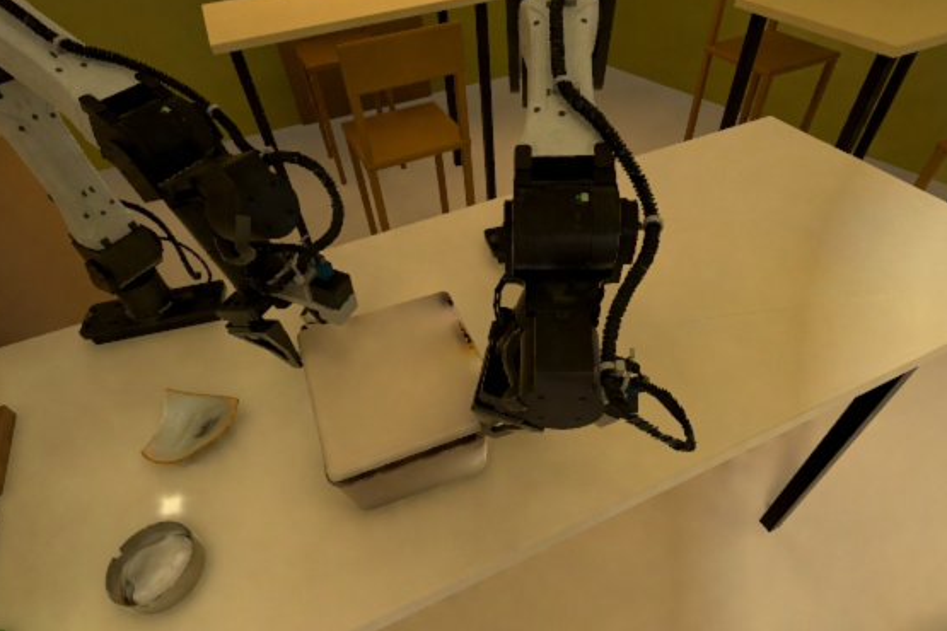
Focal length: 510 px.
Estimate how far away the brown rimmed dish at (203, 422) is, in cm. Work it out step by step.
Real size ≈ 9.1 cm
Edge pixels: (177, 461), (202, 394)
Apparent size = √((202 − 177)² + (461 − 394)²) = 72 px
Depth = focal length × real size ÷ apparent size = 510 × 9.1 ÷ 72 = 64.5 cm
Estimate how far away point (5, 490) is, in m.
0.602
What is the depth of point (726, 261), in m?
0.805
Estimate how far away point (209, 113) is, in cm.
47.7
